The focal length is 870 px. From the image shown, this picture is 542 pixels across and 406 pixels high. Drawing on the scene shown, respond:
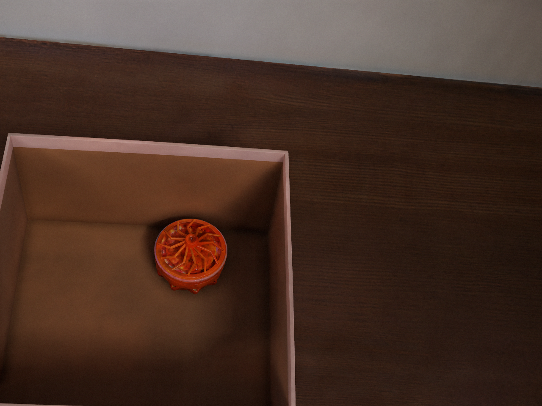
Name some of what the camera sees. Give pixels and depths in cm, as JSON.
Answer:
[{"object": "orange round slotted toy", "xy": [194, 259], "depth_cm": 61.1}]

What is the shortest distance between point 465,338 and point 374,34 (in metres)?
0.267

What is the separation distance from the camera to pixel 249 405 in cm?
58.6

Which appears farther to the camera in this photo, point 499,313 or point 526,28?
point 526,28

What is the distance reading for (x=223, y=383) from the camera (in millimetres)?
593

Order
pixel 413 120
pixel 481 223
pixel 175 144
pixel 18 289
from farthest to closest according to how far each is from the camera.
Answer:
pixel 413 120 > pixel 481 223 > pixel 18 289 > pixel 175 144

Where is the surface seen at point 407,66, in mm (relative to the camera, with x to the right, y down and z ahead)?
(121, -120, 768)

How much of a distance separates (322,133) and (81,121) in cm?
19.8

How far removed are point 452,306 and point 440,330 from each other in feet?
0.074

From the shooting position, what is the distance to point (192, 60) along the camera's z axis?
758 millimetres

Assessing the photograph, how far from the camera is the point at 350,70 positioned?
0.772m

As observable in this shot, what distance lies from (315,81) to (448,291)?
0.729ft

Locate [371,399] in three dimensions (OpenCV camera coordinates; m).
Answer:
(0.070, 0.136, 0.602)

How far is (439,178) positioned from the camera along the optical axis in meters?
0.716

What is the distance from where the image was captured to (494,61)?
2.493 feet

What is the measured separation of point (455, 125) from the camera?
0.750m

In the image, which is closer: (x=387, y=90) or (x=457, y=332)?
(x=457, y=332)

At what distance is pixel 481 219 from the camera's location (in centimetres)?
69.8
